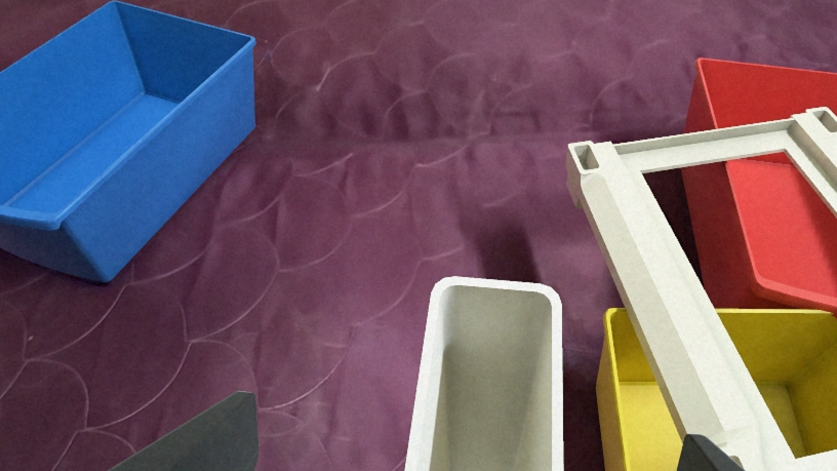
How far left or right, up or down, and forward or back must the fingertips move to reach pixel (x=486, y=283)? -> Right by 0.1 inches / up by 1.0 inches / forward by 0.2 inches
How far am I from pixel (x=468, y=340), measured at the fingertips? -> 0.7 inches
